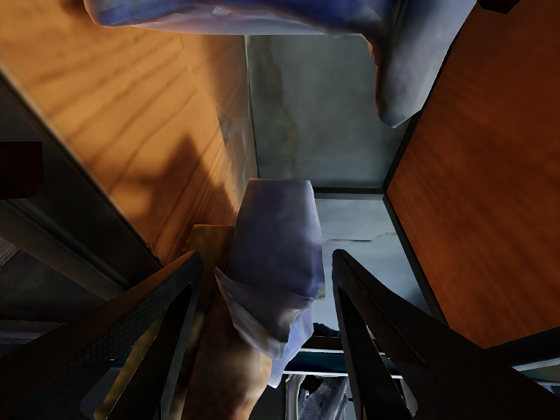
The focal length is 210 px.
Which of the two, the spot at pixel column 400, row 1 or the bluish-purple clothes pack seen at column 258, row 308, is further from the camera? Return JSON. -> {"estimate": "bluish-purple clothes pack seen at column 258, row 308"}
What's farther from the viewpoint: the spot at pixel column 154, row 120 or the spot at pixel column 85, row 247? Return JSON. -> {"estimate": "spot at pixel column 154, row 120"}
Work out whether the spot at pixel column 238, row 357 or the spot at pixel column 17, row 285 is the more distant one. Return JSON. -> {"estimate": "spot at pixel column 17, row 285"}
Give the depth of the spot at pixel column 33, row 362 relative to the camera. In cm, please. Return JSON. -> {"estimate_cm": 4.0}
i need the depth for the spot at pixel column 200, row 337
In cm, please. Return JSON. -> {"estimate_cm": 10.4}
